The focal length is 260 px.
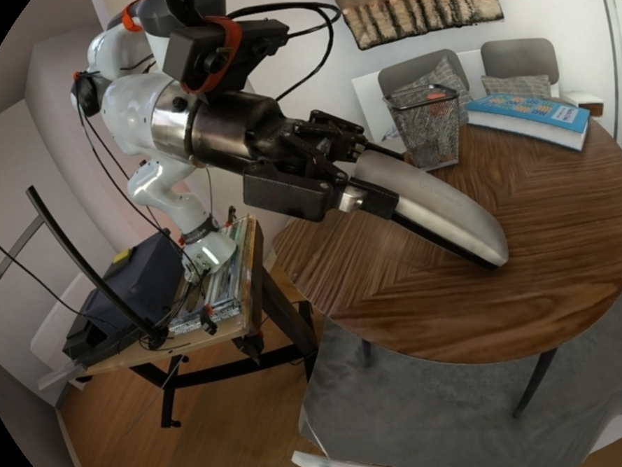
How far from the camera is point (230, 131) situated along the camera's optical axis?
18.5cm

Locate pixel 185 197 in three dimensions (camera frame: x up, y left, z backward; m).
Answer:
(0.108, 0.379, -0.715)

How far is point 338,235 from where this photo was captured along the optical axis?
0.322 metres

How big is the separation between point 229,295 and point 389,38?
1992 millimetres

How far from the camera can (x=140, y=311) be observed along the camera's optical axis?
29.26 inches

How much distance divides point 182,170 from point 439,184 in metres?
0.673

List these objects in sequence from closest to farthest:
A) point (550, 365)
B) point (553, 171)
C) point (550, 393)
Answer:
point (553, 171) < point (550, 393) < point (550, 365)

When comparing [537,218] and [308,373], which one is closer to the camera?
[537,218]

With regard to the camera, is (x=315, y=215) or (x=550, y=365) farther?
(x=550, y=365)

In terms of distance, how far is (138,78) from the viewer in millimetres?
201

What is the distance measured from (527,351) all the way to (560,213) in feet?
0.571

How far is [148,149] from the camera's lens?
0.580m

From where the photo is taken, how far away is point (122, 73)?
1.009ft

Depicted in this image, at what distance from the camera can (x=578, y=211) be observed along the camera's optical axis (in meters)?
0.180

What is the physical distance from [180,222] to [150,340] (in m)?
0.400

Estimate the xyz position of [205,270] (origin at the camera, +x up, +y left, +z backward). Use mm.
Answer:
(-114, 328, -757)

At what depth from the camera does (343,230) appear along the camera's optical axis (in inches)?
12.80
